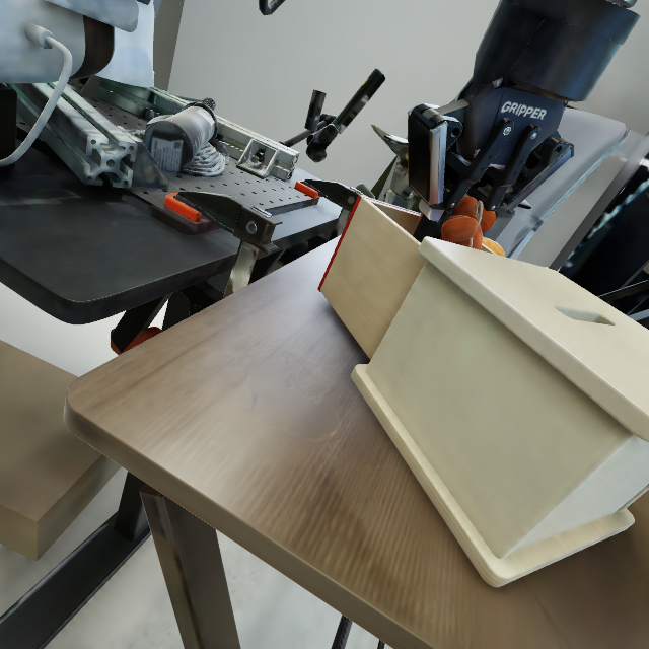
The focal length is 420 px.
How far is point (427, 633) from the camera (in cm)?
16.8
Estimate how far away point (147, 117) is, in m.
0.593
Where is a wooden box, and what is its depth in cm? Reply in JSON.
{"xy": [467, 391], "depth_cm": 22.0}
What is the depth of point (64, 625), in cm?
67.6
